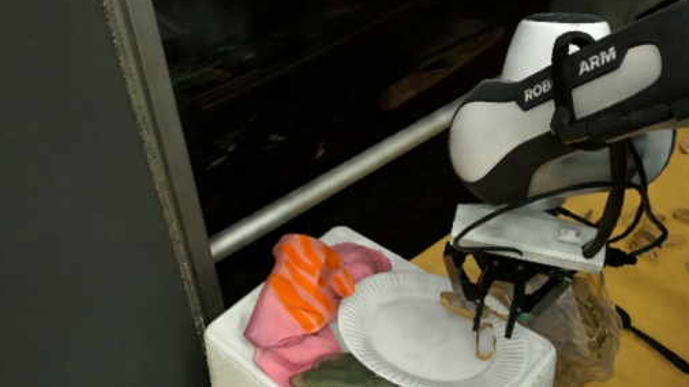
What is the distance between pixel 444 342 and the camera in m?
0.828

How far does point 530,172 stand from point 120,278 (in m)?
0.525

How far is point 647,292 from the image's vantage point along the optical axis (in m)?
1.111

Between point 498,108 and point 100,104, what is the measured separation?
0.407m

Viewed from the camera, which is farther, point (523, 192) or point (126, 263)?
point (126, 263)

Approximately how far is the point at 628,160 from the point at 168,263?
0.557 metres

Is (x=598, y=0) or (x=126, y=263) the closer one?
(x=126, y=263)

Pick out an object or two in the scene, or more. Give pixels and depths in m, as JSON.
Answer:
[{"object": "black spoon", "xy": [682, 367], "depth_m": 0.995}]

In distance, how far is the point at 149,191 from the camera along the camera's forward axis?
2.634 ft

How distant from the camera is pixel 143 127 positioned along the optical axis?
2.535 feet

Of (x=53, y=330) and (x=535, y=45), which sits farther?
(x=53, y=330)

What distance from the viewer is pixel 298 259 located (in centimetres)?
83.5

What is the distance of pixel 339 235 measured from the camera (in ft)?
3.299

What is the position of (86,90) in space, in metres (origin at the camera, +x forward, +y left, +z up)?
(0.693, 0.255, 0.102)

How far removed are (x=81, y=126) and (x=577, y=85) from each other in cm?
48.5

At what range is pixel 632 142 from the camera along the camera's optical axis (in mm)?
550

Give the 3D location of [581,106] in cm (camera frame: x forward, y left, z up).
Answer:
(45.4, -15.0, 5.5)

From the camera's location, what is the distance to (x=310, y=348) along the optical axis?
32.40 inches
